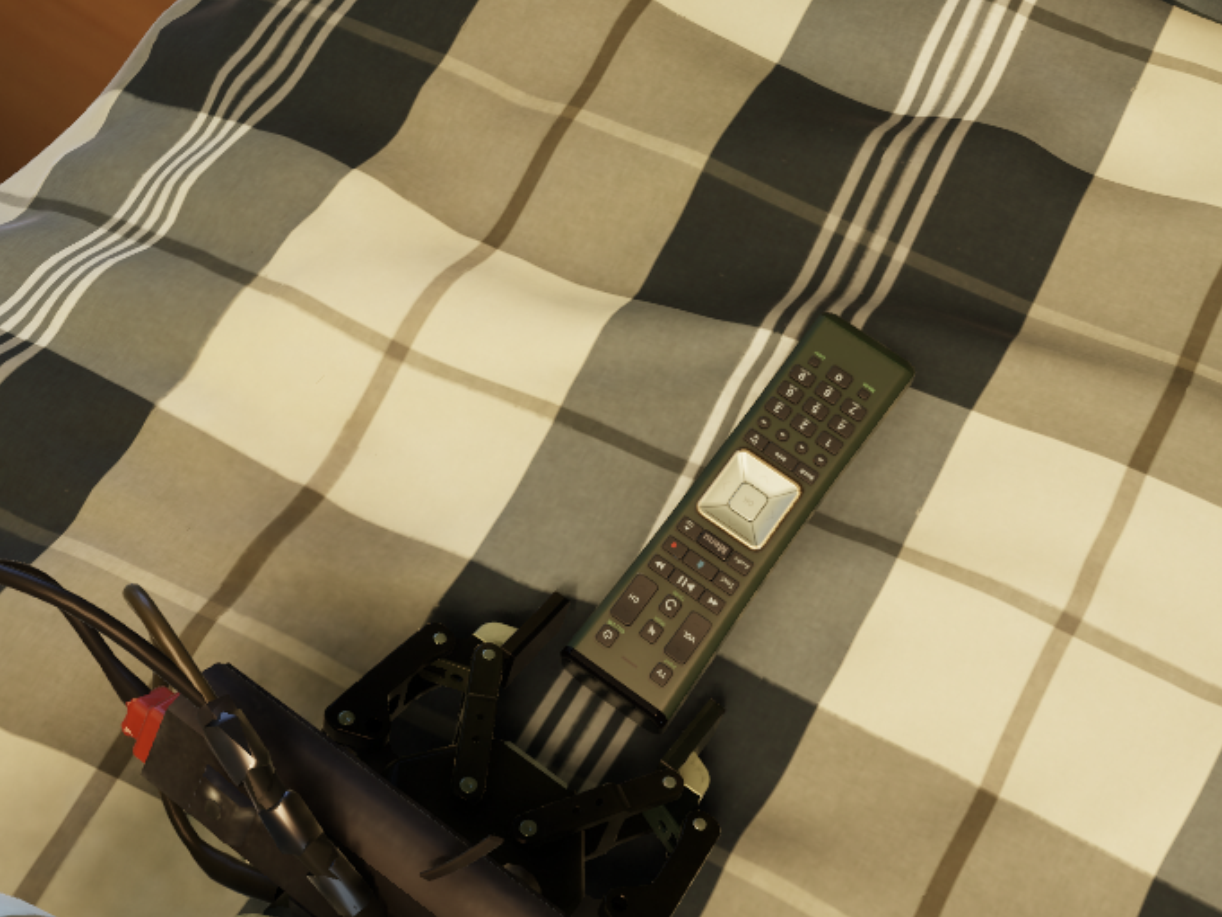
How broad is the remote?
4.8 cm
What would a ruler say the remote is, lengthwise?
18.8 cm
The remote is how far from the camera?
57.8 cm
